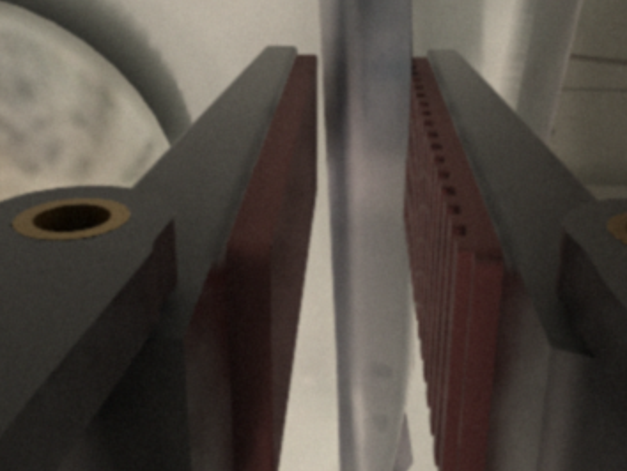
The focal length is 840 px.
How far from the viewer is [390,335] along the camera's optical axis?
0.427ft

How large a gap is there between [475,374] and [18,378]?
0.036 meters

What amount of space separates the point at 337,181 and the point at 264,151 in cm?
4.2

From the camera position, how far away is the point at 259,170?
0.071 m

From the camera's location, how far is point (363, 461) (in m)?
0.146

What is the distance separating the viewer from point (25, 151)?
152mm

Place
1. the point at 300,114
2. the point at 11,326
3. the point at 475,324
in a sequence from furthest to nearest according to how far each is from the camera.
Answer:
the point at 300,114 → the point at 475,324 → the point at 11,326

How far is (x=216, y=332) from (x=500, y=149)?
3.3cm

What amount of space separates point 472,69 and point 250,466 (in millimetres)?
62

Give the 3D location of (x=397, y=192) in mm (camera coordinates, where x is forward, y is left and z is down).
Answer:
(117, -12, -6)

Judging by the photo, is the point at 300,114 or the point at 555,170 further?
the point at 300,114

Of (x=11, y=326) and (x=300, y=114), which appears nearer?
(x=11, y=326)

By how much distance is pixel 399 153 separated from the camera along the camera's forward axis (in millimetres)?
113

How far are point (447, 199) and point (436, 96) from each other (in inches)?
1.35

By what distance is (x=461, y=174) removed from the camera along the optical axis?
0.070 meters

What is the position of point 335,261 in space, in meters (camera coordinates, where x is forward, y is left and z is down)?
(0.125, -0.003, 0.004)

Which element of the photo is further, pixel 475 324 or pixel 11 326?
pixel 475 324

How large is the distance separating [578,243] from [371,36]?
6.9cm

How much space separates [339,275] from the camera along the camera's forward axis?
0.126 metres

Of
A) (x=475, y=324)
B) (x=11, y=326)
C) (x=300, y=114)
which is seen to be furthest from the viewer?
(x=300, y=114)

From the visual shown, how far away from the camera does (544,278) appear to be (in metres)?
0.049

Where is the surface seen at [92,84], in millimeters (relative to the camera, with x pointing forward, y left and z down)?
(148, 38, -27)

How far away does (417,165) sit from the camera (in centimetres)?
9.4
